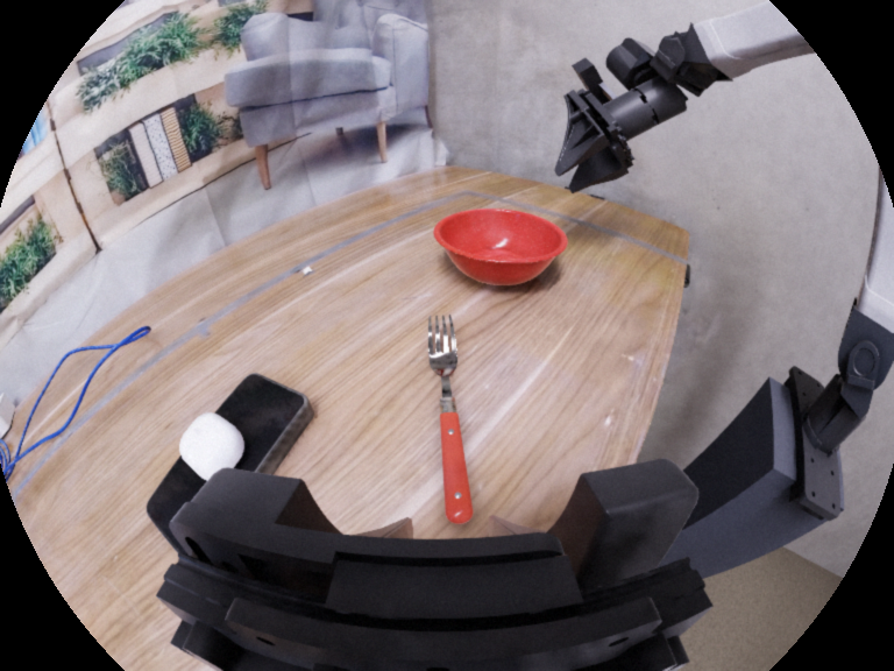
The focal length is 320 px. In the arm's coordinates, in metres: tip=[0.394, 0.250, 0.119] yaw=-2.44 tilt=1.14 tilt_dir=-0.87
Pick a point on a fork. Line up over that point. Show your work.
Fork: pixel (462, 507)
Where the gripper would land: (451, 541)
Offset right in the image ~ 0.007 m
Offset up in the image ~ 0.019 m
Image right, in the arm's axes = (cos(yaw), sin(yaw)) = (cos(-2.44), sin(-2.44)) = (-0.764, -0.645)
Image up, in the arm's axes = (-sin(yaw), cos(yaw)) = (0.645, -0.764)
Move = offset right * image right + offset up * image up = 0.007 * (-0.764, -0.645) + 0.019 * (0.645, -0.764) = (0.007, -0.019) m
Goal = tip + move = (0.394, 0.250) + (0.007, -0.019) = (0.401, 0.231) m
Distance to move = sqrt(0.007**2 + (-0.019)**2) = 0.02025 m
Lined up to begin with (within 0.02 m)? 0.02025 >= 0.02, so no
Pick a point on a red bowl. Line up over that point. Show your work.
Red bowl: pixel (499, 260)
Where the gripper would land: (451, 541)
Offset right in the image ~ 0.055 m
Offset up in the image ~ 0.238 m
Image right, in the arm's axes = (cos(yaw), sin(yaw)) = (cos(-2.44), sin(-2.44)) = (-0.764, -0.645)
Image up, in the arm's axes = (-sin(yaw), cos(yaw)) = (0.645, -0.764)
Move = offset right * image right + offset up * image up = 0.055 * (-0.764, -0.645) + 0.238 * (0.645, -0.764) = (0.111, -0.217) m
Goal = tip + move = (0.394, 0.250) + (0.111, -0.217) = (0.505, 0.033) m
Distance to move = sqrt(0.111**2 + (-0.217)**2) = 0.244 m
Lined up to begin with (within 0.02 m)? 0.244 >= 0.02, so no
